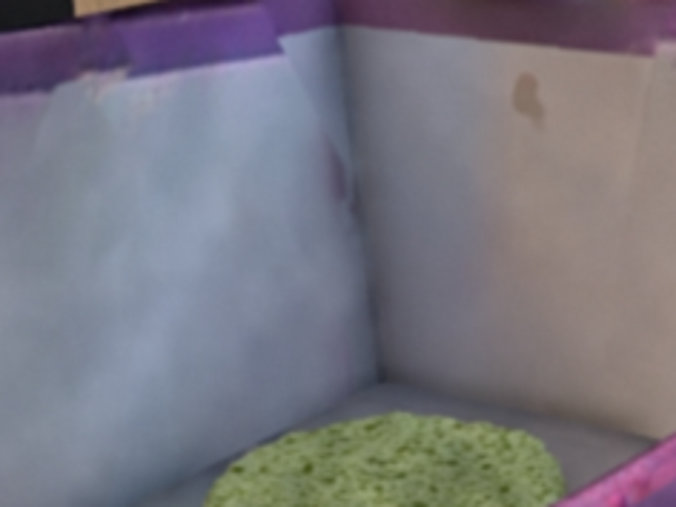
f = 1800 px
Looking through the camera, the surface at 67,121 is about forty-one centimetres away.
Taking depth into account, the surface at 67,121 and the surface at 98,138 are one centimetre apart.
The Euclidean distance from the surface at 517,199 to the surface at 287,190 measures six centimetres.
